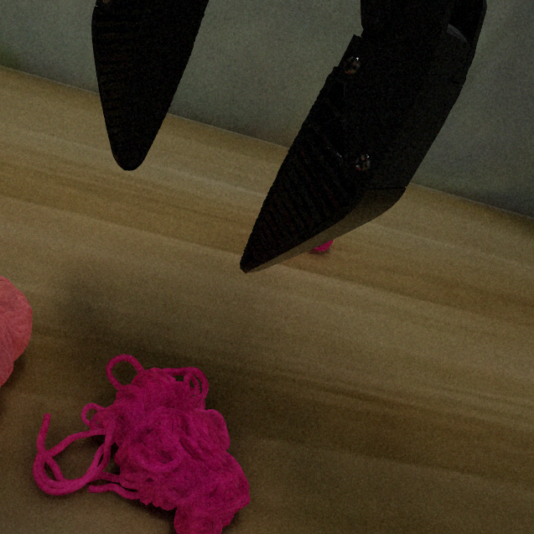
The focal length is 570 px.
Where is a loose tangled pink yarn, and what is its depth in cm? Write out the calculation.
Location: (162, 445)
Endpoints: (130, 499), (183, 367)
Size in the image = sqrt((183 - 130)^2 + (499 - 367)^2) = 142 px
Real size ≈ 5.5 cm
Distance = focal length * real size / size in the image = 570 * 5.5 / 142 = 22.1 cm
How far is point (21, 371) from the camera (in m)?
0.241
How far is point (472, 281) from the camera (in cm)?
42.0
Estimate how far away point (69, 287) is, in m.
0.289
